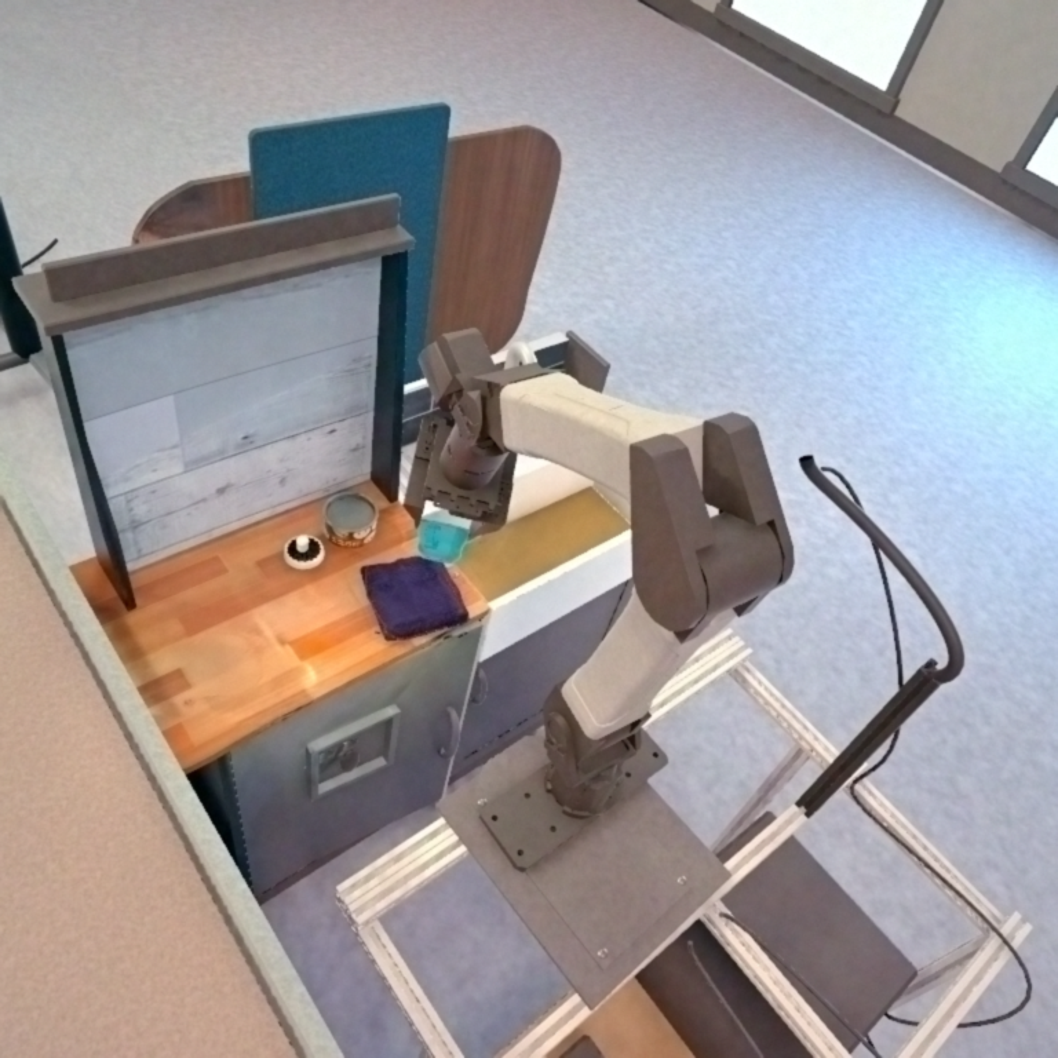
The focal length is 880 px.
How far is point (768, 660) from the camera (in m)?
1.731
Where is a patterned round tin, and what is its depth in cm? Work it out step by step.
Pixel: (356, 509)
Opposite edges: (324, 520), (377, 520)
Size in the image = 377 − 324 = 53 px
Actual size ≈ 6.1 cm
Distance = focal length × actual size ÷ size in the image = 880 × 6.1 ÷ 53 = 101.3 cm
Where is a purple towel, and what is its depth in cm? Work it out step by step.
Pixel: (415, 593)
Opposite edges: (372, 606), (455, 583)
Size in the image = √((455 − 372)² + (606 − 583)²) = 86 px
Actual size ≈ 10.3 cm
Distance = focal length × actual size ÷ size in the image = 880 × 10.3 ÷ 86 = 105.4 cm
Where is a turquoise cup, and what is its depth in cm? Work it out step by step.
Pixel: (436, 547)
Opposite edges: (418, 537), (464, 546)
Size in the image = √((464 − 418)² + (546 − 537)²) = 47 px
Actual size ≈ 5.0 cm
Distance = focal length × actual size ÷ size in the image = 880 × 5.0 ÷ 47 = 93.6 cm
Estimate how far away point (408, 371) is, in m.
2.024
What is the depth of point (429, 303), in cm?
191.8
